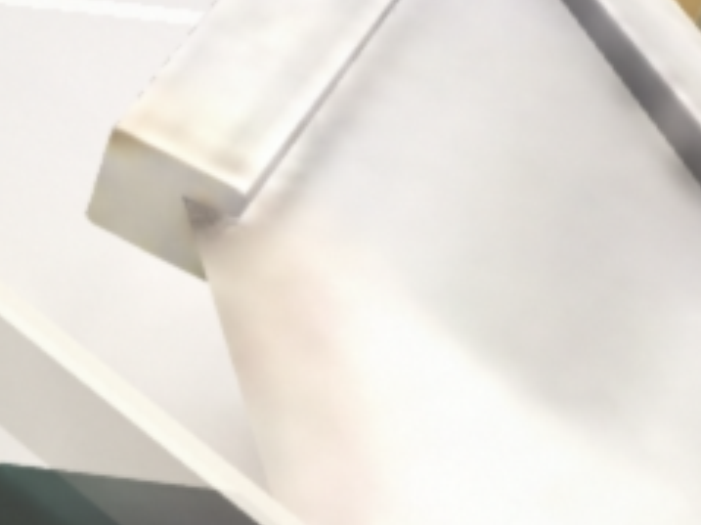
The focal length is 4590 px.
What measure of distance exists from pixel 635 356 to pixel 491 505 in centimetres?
2.9

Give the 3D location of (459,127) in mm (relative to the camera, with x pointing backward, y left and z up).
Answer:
(-550, -13, 16)

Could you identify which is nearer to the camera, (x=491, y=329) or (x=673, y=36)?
(x=491, y=329)

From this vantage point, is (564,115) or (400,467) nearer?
(400,467)

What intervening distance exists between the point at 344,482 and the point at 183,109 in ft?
0.170

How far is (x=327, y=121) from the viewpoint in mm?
546

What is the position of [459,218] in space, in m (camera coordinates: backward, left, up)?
(-0.540, -0.013, 0.005)

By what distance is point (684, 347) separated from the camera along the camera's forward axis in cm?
53.2

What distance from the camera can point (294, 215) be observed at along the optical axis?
1.753 ft

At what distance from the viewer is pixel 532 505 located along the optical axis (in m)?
0.513

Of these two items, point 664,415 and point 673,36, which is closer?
point 664,415

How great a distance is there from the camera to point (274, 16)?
21.75 inches

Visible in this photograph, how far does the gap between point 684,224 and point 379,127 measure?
0.038 metres

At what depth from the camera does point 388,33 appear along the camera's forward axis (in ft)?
1.835

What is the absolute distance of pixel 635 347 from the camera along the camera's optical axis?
531mm

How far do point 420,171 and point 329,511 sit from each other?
0.051 meters

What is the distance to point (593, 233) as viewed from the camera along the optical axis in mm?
542

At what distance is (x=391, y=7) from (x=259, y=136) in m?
0.033

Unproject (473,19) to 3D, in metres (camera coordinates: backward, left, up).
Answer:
(-0.564, -0.015, 0.030)

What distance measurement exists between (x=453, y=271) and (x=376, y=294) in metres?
0.011

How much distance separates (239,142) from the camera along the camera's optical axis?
53.5cm
